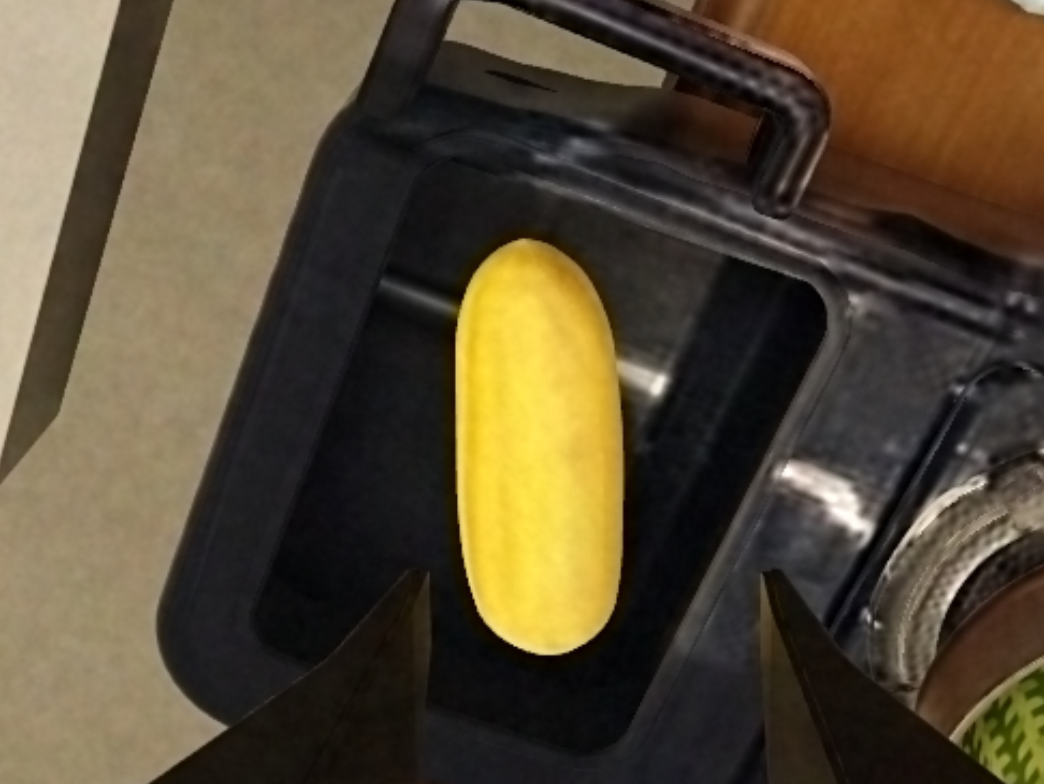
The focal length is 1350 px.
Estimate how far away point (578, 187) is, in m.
0.24
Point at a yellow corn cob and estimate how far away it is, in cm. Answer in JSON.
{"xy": [548, 331], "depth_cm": 24.9}
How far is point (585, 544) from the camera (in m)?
0.27
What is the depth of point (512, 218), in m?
0.27
